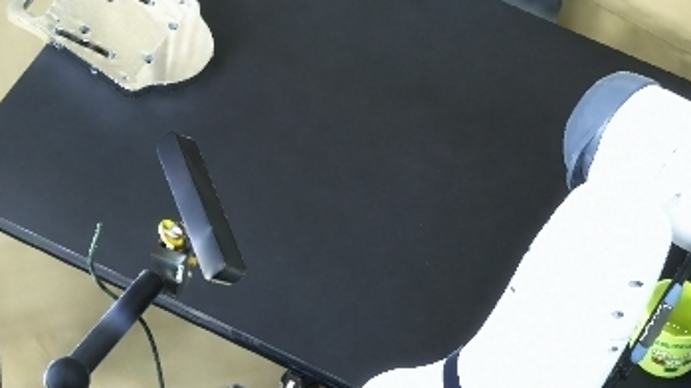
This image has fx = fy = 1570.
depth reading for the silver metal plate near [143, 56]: 7ft
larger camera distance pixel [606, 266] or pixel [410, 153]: pixel [410, 153]
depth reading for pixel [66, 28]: 7ft
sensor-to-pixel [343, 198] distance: 7ft
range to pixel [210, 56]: 7ft
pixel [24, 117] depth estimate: 7ft
